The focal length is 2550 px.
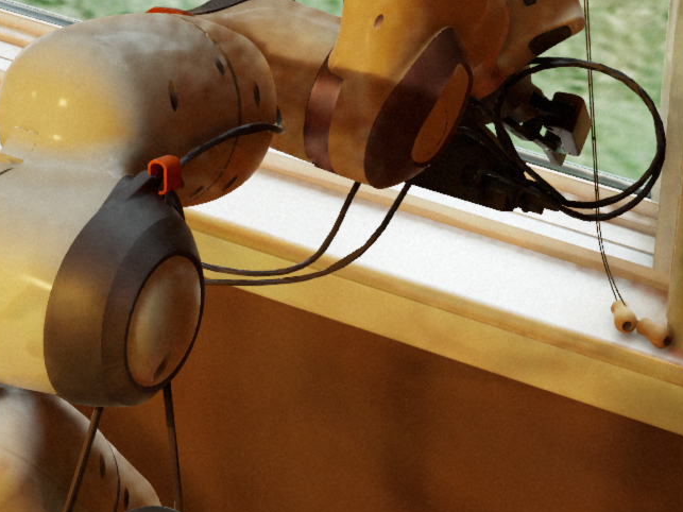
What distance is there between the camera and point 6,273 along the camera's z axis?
4.131ft

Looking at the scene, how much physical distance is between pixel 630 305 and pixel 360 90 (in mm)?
592

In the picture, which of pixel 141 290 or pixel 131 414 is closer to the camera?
pixel 141 290

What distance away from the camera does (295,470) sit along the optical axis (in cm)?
239.5

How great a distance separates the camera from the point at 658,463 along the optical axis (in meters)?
2.172

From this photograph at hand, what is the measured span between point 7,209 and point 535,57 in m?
0.557

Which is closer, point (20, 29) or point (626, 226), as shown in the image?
point (626, 226)

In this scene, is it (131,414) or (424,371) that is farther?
(131,414)

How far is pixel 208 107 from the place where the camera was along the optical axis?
4.483ft

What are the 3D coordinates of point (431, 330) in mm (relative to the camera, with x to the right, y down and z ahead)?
(78, 64, 2191)

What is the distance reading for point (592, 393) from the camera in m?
2.138

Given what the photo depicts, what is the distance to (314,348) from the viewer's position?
230.3cm

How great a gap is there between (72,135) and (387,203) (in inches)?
37.25

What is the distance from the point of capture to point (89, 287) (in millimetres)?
1243

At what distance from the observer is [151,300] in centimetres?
125.5

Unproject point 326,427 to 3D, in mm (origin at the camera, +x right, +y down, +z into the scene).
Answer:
(-14, 158, 2346)

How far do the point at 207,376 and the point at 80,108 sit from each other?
43.00 inches
